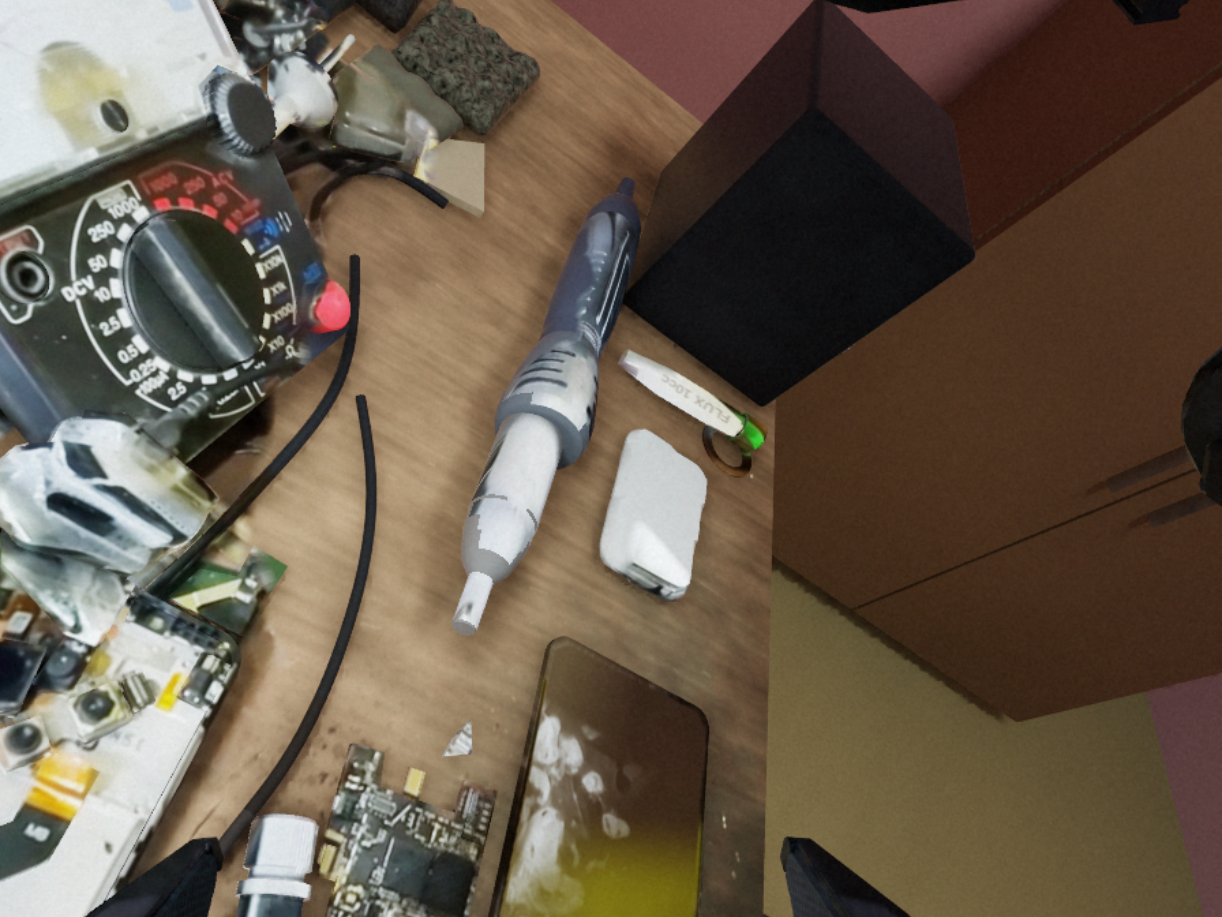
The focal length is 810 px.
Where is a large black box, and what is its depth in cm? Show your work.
Position in the image: (749, 255)
Edge pixels: (692, 356), (926, 92)
Span in the image = sqrt((926 - 692)**2 + (356 - 92)**2) = 353 px
True span ~ 16.6 cm
Distance from the camera = focal length * true span / span in the image = 810 * 16.6 / 353 = 38.1 cm
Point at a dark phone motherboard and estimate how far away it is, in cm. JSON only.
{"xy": [418, 845], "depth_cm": 22.0}
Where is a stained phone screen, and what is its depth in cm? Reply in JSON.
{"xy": [598, 910], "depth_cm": 23.8}
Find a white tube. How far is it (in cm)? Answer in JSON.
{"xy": [647, 369], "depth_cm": 36.1}
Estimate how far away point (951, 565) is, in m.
1.415
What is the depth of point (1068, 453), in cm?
118.1
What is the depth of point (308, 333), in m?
0.246
